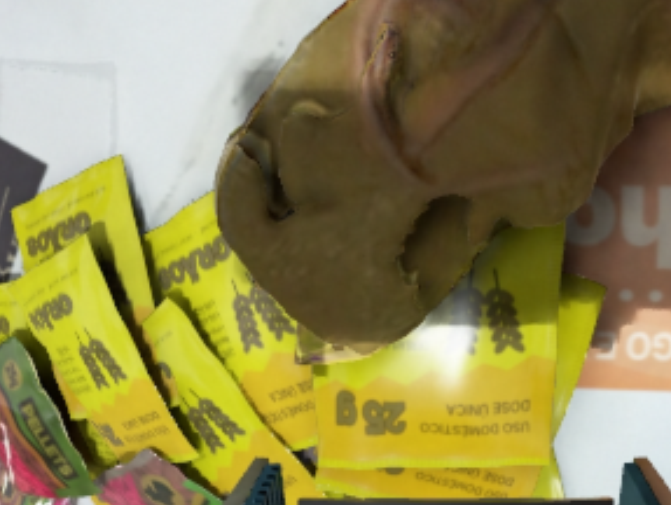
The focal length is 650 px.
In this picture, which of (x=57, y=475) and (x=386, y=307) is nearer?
(x=386, y=307)

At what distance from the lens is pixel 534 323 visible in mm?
196

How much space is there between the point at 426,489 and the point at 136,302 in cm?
13.8

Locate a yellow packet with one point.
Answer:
(99, 377)

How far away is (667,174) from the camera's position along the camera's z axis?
18.7 centimetres

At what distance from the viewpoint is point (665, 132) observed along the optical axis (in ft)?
0.605

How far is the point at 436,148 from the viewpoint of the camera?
0.576 ft

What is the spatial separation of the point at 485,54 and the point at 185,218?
13.4 centimetres

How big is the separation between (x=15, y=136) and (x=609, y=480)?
30.2 cm

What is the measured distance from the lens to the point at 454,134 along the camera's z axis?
17.3cm

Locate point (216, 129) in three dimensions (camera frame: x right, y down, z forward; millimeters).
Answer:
(-46, -47, 243)

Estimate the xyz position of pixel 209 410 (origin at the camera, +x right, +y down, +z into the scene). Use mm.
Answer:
(-52, 63, 257)

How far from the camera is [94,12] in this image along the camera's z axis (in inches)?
9.83

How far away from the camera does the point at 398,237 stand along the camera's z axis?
185 millimetres

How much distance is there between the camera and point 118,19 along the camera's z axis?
24.6 cm

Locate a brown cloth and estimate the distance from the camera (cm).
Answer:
(440, 61), 17.3 cm

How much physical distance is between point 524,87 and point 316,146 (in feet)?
0.198
